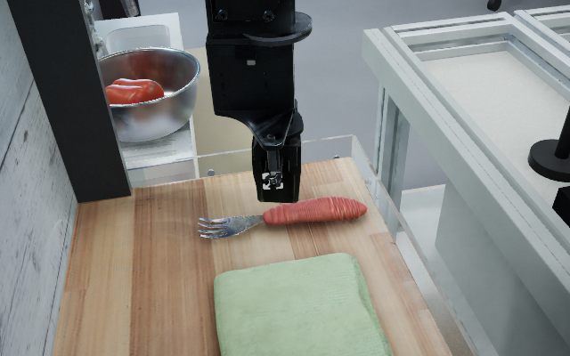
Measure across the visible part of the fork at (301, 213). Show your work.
Physical span ≈ 12.6 cm
Endpoints: (205, 227), (364, 204)
Apparent span = √((364 − 205)² + (227 − 204)²) = 161 px
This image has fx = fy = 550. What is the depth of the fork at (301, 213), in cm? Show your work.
Depth = focal length × physical span ÷ apparent span = 550 × 12.6 ÷ 161 = 43.0 cm
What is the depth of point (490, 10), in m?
2.074
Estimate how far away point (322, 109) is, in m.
1.559
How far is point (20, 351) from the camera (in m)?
0.301
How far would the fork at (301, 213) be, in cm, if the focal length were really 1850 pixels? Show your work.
Depth = focal length × physical span ÷ apparent span = 1850 × 12.6 ÷ 161 = 144.8 cm
